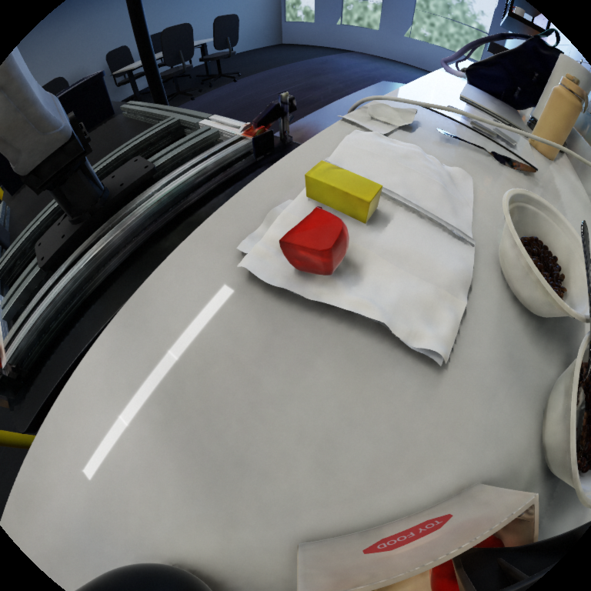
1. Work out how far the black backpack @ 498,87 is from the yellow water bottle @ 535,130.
15.1 inches.
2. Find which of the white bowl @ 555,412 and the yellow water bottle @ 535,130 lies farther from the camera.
The yellow water bottle.
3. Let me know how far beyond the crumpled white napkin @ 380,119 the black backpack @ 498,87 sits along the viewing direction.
7.0 inches.
